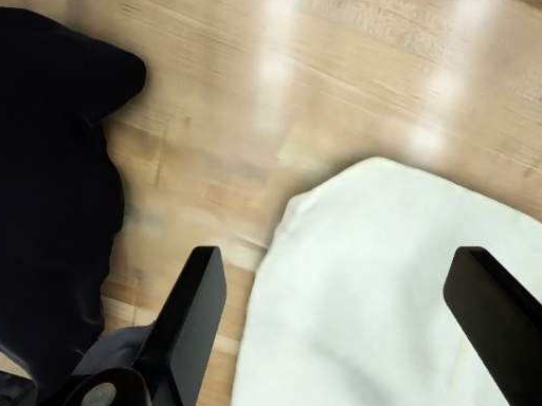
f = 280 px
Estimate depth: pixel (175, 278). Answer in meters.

0.319 m

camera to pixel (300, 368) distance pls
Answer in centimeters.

31.1 cm

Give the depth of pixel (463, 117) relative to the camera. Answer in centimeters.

21.1 cm

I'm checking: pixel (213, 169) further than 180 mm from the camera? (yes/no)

yes

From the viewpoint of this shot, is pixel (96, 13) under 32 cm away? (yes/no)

yes

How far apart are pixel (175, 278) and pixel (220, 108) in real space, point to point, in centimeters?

19.2 cm

